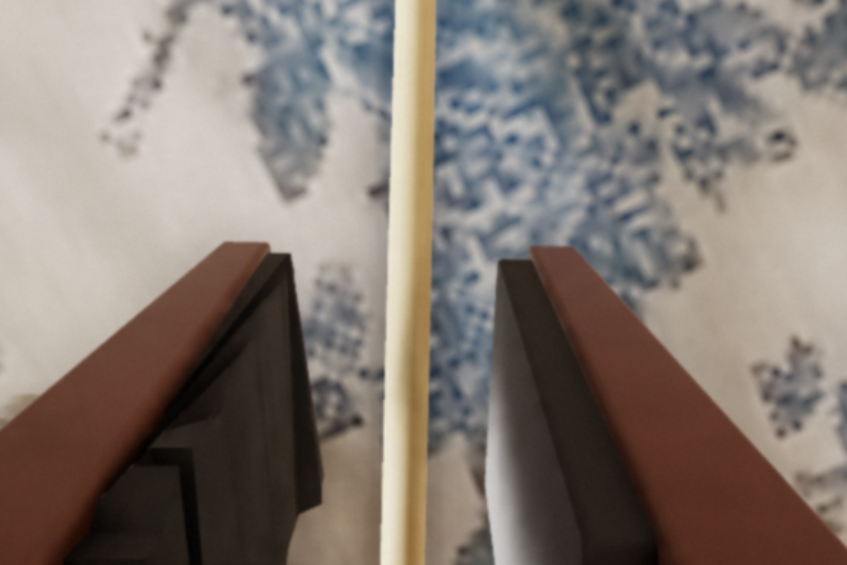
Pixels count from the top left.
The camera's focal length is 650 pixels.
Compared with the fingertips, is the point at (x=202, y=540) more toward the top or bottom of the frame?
Bottom

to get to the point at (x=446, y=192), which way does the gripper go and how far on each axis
Right: 0.2 inches, up: 0.5 inches, forward: 1.0 inches

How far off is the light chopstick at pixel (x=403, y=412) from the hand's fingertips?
0.4 inches

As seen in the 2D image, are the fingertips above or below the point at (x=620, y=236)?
Below

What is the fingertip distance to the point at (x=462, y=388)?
1.0 inches

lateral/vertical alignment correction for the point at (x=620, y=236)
Right: 1.1 inches, up: 0.2 inches

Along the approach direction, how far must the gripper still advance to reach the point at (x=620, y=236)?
1.0 inches

